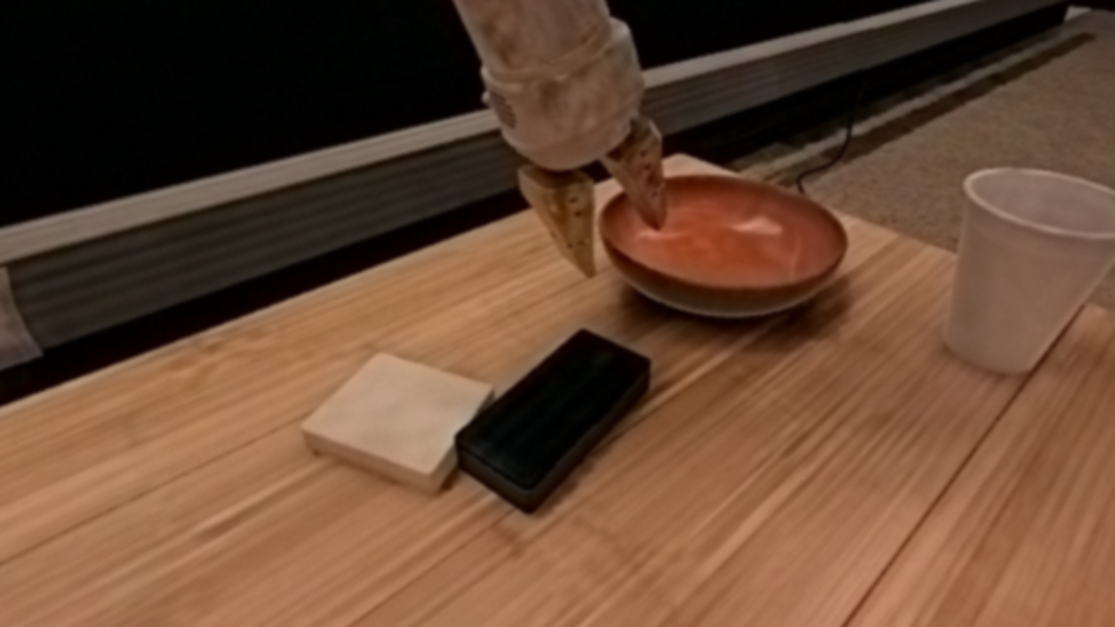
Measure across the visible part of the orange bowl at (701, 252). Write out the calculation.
True size ≈ 20.0 cm
Edge pixels: (603, 244), (847, 244)
Size in the image = 847 − 603 = 244 px
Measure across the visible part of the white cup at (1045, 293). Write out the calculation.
True size ≈ 13.3 cm
Edge pixels: (1036, 361), (1061, 175)
Size in the image = √((1061 − 1036)² + (361 − 175)²) = 188 px
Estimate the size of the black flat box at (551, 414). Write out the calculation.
True size ≈ 13.0 cm
Edge pixels: (482, 484), (620, 346)
Size in the image = √((620 − 482)² + (484 − 346)²) = 195 px
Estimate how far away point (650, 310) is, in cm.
51.3
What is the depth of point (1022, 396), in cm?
42.9
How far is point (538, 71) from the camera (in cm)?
33.6
